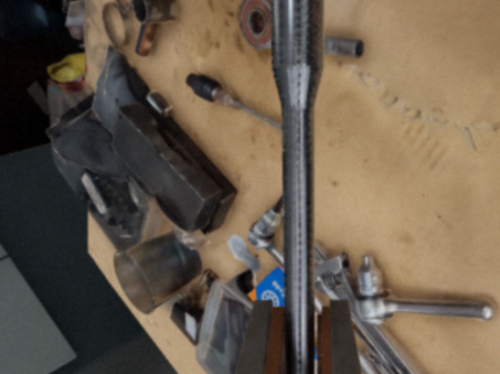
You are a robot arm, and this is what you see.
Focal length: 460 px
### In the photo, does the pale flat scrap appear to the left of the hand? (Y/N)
Y

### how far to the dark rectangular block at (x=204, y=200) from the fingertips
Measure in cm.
32.4

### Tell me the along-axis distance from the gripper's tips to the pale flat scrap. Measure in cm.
29.8

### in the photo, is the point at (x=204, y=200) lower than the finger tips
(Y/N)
N

